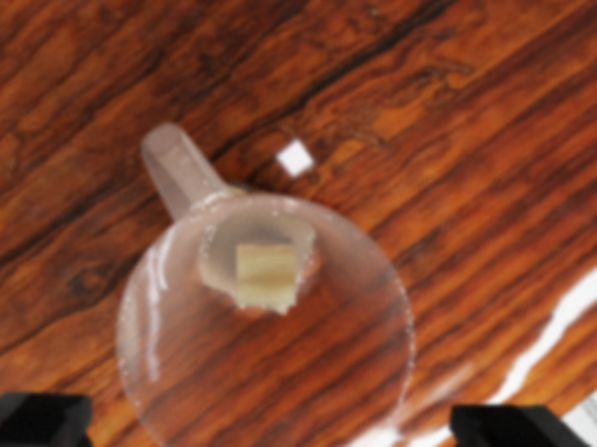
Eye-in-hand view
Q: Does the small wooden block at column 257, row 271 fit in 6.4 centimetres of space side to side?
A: Yes
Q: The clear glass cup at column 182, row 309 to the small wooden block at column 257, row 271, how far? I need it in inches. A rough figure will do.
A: 2 inches
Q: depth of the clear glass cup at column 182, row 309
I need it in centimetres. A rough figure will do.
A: 20 centimetres
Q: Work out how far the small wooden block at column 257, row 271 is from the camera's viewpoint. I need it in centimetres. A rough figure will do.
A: 24 centimetres
